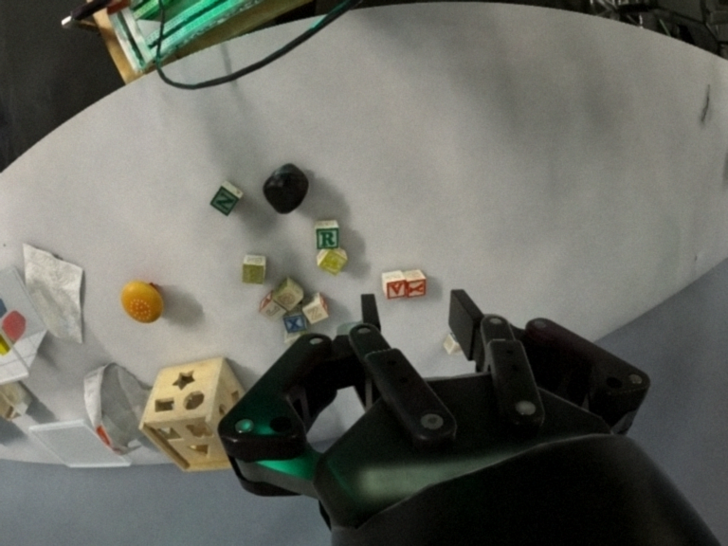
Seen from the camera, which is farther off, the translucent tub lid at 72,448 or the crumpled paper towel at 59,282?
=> The translucent tub lid sits farther back.
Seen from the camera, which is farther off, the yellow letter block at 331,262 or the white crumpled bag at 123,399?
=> The white crumpled bag sits farther back.
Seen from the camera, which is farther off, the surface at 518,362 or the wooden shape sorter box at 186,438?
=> The wooden shape sorter box at 186,438 sits farther back.
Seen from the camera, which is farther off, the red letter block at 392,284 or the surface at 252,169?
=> The red letter block at 392,284 sits farther back.
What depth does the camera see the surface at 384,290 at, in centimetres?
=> The surface at 384,290 sits about 51 cm away.
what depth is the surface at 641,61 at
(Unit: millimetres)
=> Somewhere near 388 mm.
